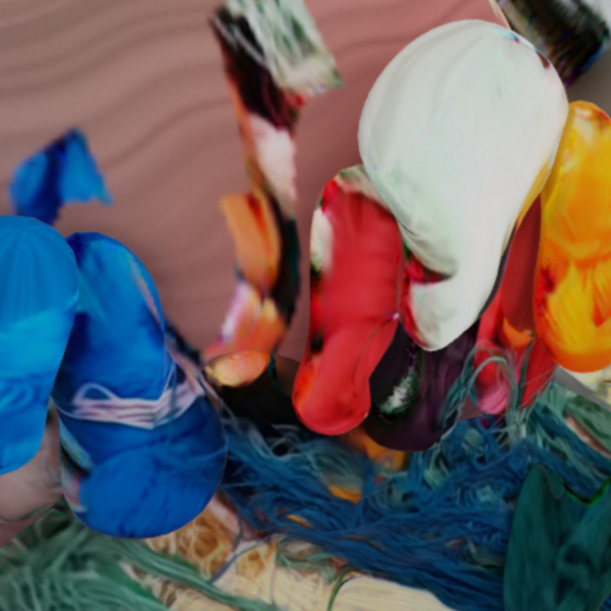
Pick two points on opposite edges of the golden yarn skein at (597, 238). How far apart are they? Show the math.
Physical size ≈ 14.9 cm
Endpoints: (587, 373), (607, 114)
Size in pixels = √((607 − 587)² + (373 − 114)²) = 260 px
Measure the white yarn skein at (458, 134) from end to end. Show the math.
Physical size ≈ 14.3 cm
Endpoints: (397, 273), (506, 28)
Size in pixels = √((506 − 397)² + (273 − 28)²) = 268 px
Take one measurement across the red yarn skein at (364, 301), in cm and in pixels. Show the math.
Physical size ≈ 4.5 cm
Endpoints: (309, 295), (395, 305)
Size in pixels = √((395 − 309)² + (305 − 295)²) = 87 px
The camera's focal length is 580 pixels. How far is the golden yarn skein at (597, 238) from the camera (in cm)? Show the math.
Distance = focal length × physical size / size in pixels = 580 × 14.9 / 260 = 33.2 cm
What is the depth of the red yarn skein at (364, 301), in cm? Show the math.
Distance = focal length × physical size / size in pixels = 580 × 4.5 / 87 = 30.0 cm
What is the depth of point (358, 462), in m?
0.35
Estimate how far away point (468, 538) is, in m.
0.45
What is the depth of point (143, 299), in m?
0.26
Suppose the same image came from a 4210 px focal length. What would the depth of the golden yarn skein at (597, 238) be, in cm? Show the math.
Distance = focal length × physical size / size in pixels = 4210 × 14.9 / 260 = 241.3 cm
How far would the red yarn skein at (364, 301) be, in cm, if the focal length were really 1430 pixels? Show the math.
Distance = focal length × physical size / size in pixels = 1430 × 4.5 / 87 = 74.0 cm
